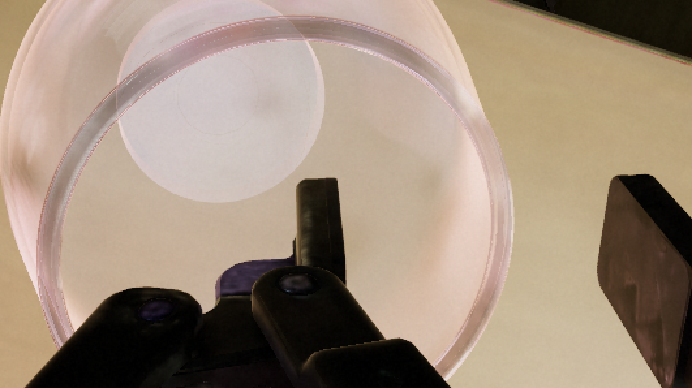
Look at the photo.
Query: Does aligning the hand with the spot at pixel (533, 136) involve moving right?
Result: Yep
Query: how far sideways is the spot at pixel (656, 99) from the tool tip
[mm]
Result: 70 millimetres to the right
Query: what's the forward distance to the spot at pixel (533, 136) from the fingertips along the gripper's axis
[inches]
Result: 3.7 inches
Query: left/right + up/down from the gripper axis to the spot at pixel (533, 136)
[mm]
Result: 35 millimetres to the right / 16 millimetres down
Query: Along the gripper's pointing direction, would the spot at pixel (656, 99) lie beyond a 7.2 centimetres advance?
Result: Yep
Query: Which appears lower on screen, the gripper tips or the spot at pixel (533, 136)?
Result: The gripper tips
